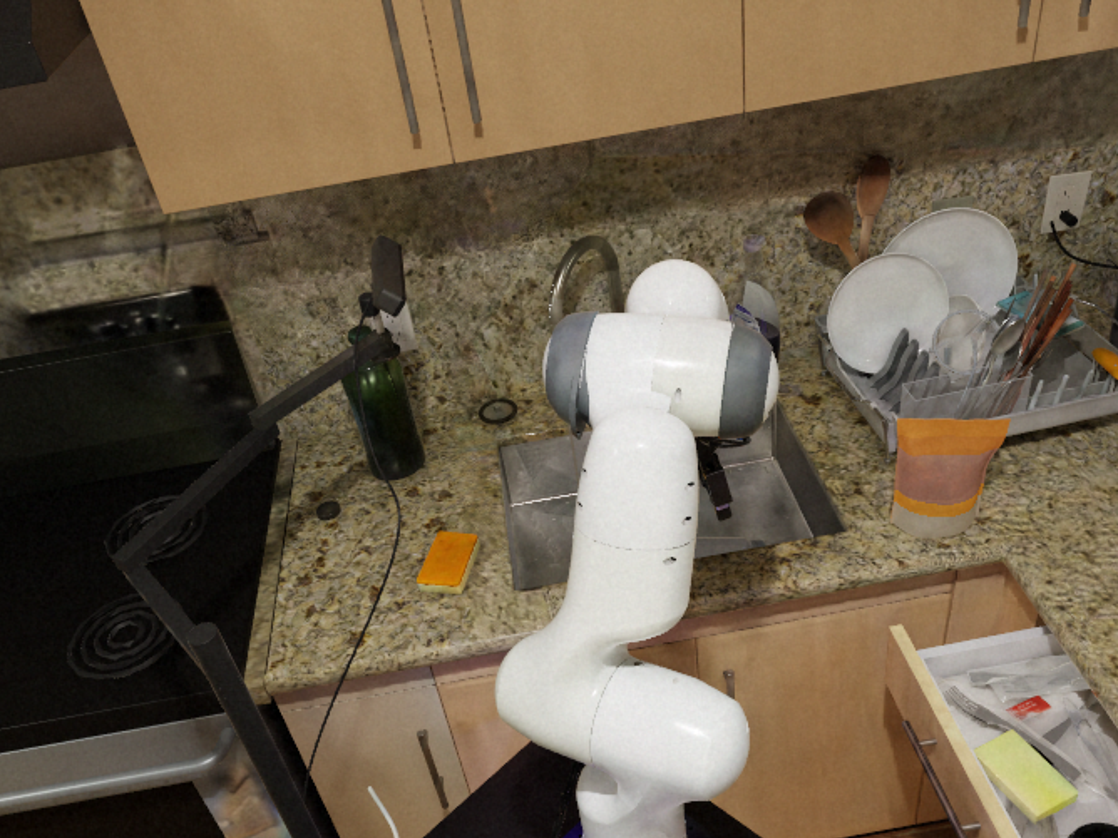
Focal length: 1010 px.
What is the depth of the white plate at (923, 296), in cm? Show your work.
Physical span ≈ 20.9 cm
Opposite edges: (828, 332), (946, 286)
Span in the image = √((946 − 828)² + (332 − 286)²) = 127 px
Distance from the camera = focal length × physical span ÷ span in the image = 1010 × 20.9 ÷ 127 = 166.2 cm
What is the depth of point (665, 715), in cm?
90.2
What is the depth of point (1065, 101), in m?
1.709
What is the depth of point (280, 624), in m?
1.548
